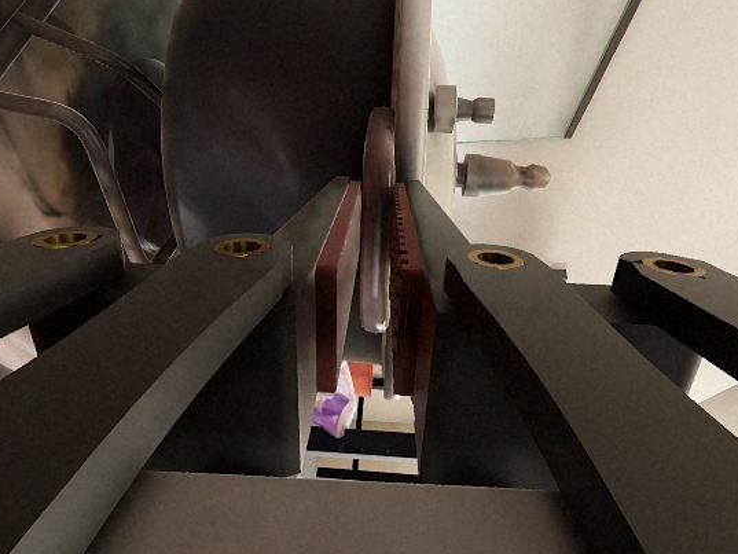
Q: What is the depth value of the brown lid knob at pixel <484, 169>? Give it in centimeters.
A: 23.6
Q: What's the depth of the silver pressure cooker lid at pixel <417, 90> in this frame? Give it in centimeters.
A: 12.7
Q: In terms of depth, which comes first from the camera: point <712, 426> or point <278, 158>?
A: point <712, 426>
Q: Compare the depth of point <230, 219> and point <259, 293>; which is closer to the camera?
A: point <259, 293>
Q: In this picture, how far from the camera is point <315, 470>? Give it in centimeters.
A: 170.7
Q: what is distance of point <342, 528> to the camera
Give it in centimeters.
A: 2.2
